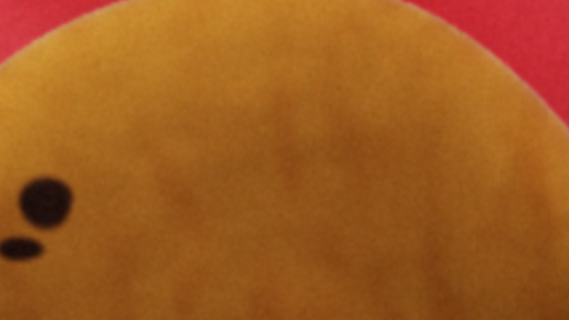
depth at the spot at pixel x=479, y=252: 0.078m
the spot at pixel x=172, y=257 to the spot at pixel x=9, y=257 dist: 0.008m
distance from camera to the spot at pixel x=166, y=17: 0.079m
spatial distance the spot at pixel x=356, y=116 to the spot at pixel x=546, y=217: 0.011m
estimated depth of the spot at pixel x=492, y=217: 0.078m
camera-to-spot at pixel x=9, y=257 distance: 0.079m
